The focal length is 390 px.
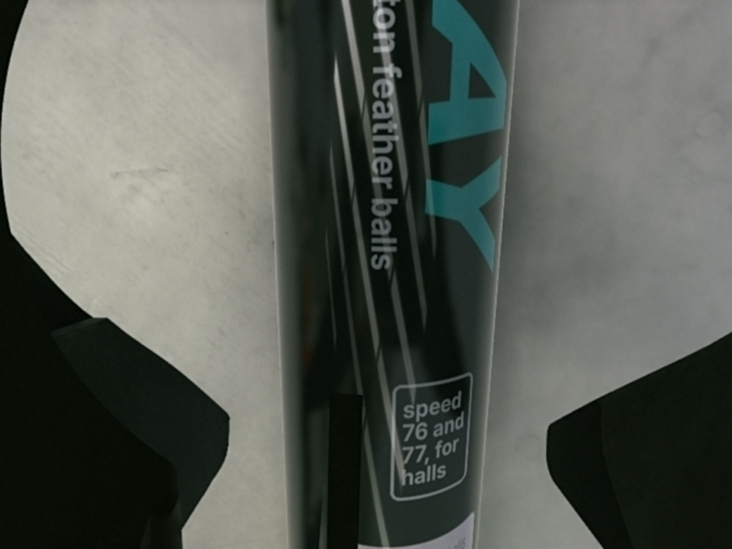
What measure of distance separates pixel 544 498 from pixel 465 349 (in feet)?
0.420

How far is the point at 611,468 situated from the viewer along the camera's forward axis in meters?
0.080

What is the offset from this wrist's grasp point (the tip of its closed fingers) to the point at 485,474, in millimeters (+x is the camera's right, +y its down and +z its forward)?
(48, 49, 69)

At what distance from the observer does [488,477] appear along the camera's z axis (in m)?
0.176

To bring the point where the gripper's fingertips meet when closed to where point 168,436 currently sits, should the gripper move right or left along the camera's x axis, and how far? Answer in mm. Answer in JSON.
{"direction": "left", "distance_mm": 44}

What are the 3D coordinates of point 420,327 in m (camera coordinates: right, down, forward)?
(0.013, 0.013, 0.092)

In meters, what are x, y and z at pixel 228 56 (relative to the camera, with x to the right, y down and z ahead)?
(-0.050, -0.080, 0.142)

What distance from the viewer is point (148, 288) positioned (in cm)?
16.1

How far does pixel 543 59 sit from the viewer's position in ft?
0.460

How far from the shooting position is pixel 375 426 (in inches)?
3.80

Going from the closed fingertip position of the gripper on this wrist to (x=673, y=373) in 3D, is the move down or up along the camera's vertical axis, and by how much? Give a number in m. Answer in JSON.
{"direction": "up", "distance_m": 0.025}

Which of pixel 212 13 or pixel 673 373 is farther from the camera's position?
pixel 212 13

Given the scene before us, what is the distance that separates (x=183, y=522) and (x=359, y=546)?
1.87 inches

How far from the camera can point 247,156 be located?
14.9 centimetres

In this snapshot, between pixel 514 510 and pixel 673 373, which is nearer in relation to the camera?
pixel 673 373

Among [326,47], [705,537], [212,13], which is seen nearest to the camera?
[705,537]

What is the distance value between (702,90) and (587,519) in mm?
152

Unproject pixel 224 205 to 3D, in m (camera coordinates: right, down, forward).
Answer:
(-0.056, -0.027, 0.153)

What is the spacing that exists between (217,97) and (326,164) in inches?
3.35

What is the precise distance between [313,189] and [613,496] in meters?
0.091

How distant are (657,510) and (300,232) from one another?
0.089m

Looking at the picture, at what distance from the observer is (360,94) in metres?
0.082

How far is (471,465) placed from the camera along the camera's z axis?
0.361 feet

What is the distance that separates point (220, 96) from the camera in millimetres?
145

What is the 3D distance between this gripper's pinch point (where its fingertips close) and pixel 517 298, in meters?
0.082

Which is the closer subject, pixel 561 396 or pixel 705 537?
pixel 705 537

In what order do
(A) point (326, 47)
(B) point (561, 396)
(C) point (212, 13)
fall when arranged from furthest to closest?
1. (B) point (561, 396)
2. (C) point (212, 13)
3. (A) point (326, 47)
